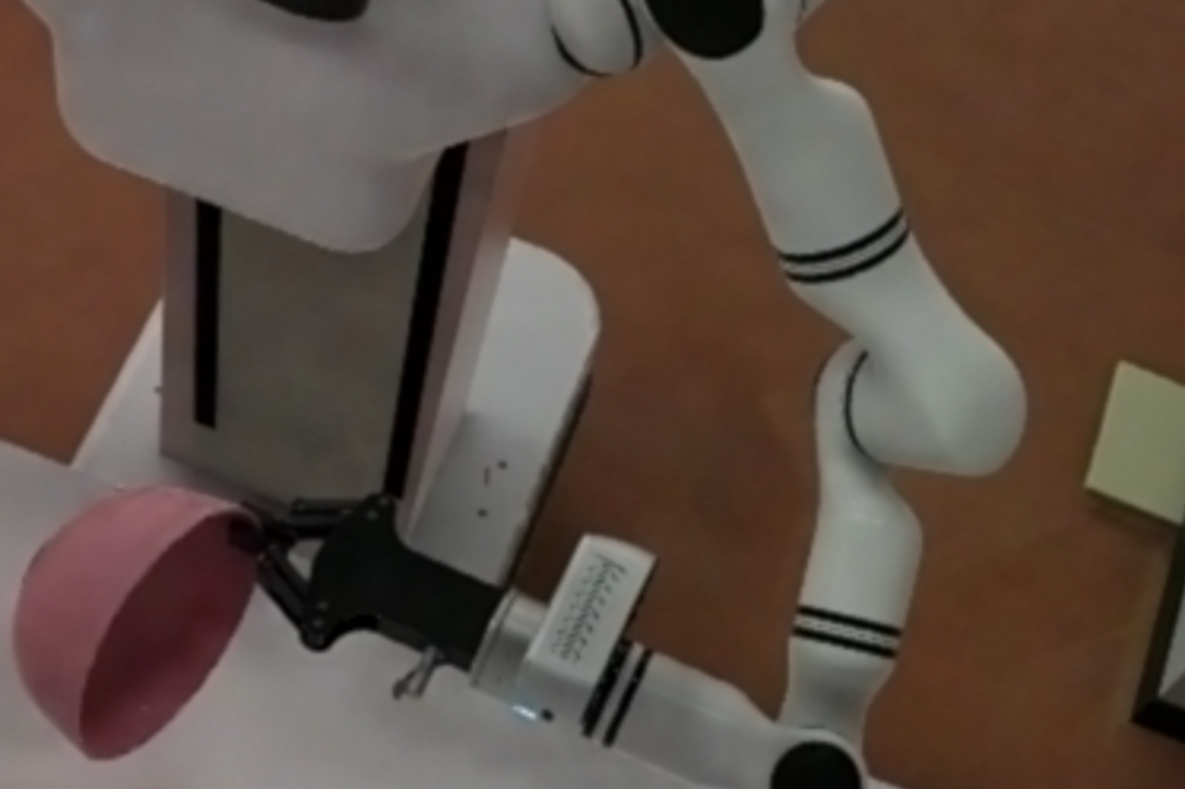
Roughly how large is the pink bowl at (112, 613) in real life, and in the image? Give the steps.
Physical span ~ 13.8 cm
Edge pixels: (35, 704), (235, 504)
Span in pixels = sqrt((235 - 35)**2 + (704 - 504)**2) = 283 px
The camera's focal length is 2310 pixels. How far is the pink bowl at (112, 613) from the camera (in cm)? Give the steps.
Depth = focal length * physical span / span in pixels = 2310 * 13.8 / 283 = 112.6 cm
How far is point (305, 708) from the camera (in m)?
1.497
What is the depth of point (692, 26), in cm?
110.3
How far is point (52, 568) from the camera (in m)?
1.130
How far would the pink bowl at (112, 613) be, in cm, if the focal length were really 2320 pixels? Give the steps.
Depth = focal length * physical span / span in pixels = 2320 * 13.8 / 283 = 113.1 cm
